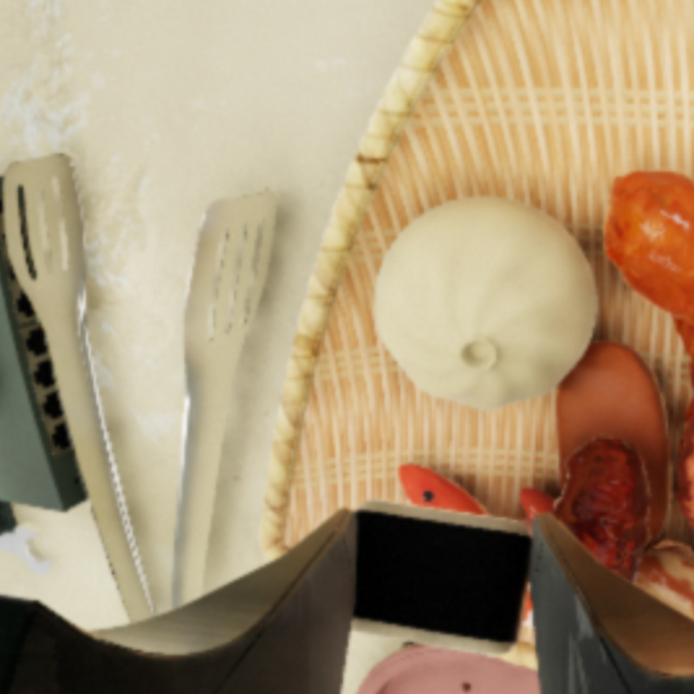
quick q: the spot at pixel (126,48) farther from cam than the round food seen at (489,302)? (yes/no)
yes
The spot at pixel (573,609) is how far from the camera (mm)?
95 millimeters
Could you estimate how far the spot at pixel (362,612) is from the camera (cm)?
14.4 centimeters
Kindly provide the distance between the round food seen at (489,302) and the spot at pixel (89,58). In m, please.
0.211 meters
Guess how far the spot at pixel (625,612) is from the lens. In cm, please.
8.4 centimeters
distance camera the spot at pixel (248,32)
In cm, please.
23.3 centimeters
